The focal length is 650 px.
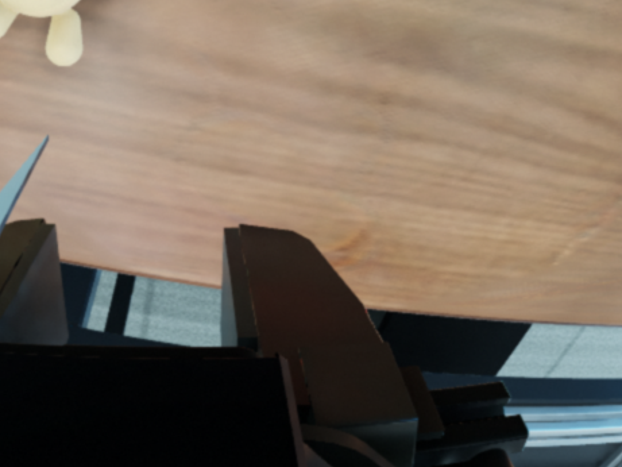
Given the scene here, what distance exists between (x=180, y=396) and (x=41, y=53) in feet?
0.642

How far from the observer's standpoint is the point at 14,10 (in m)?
0.165

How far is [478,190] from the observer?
25.2 centimetres

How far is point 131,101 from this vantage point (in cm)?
21.4

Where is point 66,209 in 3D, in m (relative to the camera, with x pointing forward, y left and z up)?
(0.244, 0.096, 0.008)

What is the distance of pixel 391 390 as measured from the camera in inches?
2.79

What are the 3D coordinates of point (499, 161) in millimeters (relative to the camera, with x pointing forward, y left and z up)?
(243, -73, 26)

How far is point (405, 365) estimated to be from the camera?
0.690 meters

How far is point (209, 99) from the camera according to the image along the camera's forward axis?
0.708 feet

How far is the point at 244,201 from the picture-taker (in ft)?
0.809

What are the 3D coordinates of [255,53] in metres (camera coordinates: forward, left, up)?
(0.206, 0.018, 0.059)

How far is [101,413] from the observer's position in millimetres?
33

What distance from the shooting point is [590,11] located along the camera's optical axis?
0.204 m
